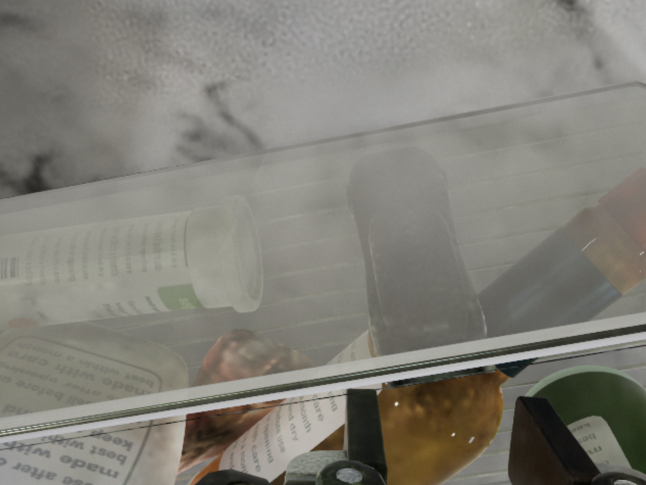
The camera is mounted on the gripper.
Q1. Assess if the spot at (x=7, y=480) is at a larger distance from the camera than the spot at (x=144, y=8).
A1. Nope.

Q2. Taking 40 cm as the threshold, is the spot at (x=137, y=94) beyond it from the camera?
A2. Nope.

Q3. Checking: how far is the spot at (x=71, y=124) from my camera right now? Round it.
A3. Approx. 21 cm.

